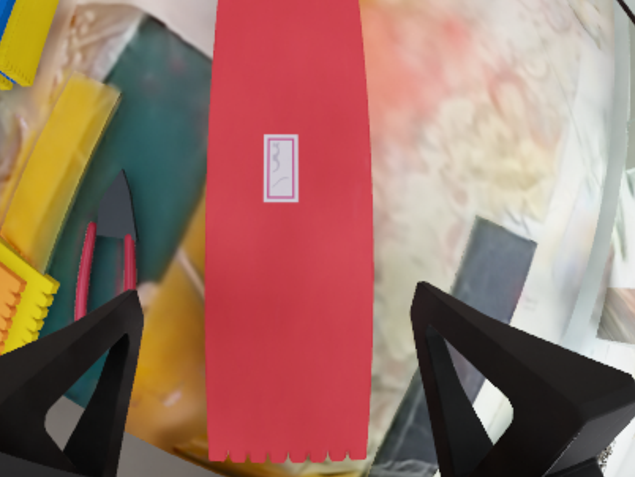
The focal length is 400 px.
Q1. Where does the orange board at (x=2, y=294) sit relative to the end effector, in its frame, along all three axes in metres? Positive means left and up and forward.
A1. [0.172, -0.061, 0.059]

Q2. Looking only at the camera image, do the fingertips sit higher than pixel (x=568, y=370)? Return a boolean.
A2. True

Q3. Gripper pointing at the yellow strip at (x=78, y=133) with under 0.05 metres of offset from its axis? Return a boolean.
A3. False

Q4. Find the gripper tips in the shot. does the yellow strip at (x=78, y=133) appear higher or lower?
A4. Higher

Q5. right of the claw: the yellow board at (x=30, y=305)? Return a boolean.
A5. False

